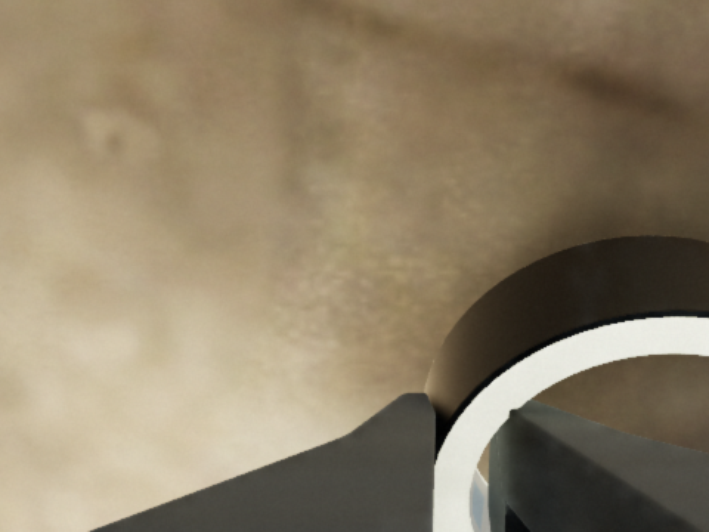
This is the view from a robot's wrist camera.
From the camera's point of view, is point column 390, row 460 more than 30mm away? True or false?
true
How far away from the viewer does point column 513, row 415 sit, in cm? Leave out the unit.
9.7
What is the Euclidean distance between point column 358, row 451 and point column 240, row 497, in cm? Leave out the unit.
1.7
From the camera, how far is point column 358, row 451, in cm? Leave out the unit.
7.4
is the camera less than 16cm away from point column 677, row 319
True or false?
true
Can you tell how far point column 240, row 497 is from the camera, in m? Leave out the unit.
0.058
